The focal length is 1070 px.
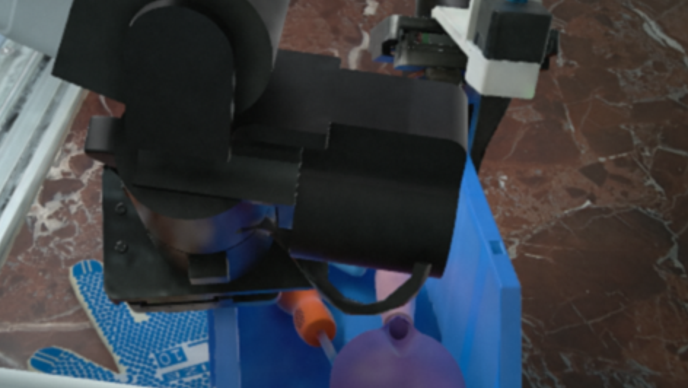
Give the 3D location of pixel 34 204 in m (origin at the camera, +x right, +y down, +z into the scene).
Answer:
(-0.236, 0.008, 0.807)

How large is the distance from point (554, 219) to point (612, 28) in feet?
1.019

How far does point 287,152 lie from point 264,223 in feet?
0.198

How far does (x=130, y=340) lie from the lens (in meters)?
0.695

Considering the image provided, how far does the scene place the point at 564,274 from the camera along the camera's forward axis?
30.68 inches

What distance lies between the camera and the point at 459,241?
1.997 ft

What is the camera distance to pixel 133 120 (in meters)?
0.351

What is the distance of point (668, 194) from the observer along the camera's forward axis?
2.816ft

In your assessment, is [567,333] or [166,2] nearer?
[166,2]

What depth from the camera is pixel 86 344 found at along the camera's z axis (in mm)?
700

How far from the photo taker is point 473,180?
1.986 ft

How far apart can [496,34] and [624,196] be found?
1.181 feet

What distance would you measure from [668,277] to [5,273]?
47.5 centimetres

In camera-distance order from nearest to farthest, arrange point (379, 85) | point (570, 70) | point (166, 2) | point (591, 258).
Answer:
point (166, 2) → point (379, 85) → point (591, 258) → point (570, 70)

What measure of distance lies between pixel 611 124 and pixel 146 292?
22.17 inches

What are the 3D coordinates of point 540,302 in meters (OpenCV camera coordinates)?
(0.137, 0.076, 0.756)

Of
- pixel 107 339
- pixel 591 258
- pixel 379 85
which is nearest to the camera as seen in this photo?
pixel 379 85

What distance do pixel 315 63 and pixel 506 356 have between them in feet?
0.670

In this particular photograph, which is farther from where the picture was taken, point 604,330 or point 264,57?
point 604,330

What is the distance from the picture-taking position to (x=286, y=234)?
440 millimetres

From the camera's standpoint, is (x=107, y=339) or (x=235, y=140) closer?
(x=235, y=140)

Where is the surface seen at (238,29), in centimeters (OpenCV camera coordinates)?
(-3.3, -5.1, 33.2)

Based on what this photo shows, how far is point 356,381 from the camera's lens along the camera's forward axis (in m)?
0.533
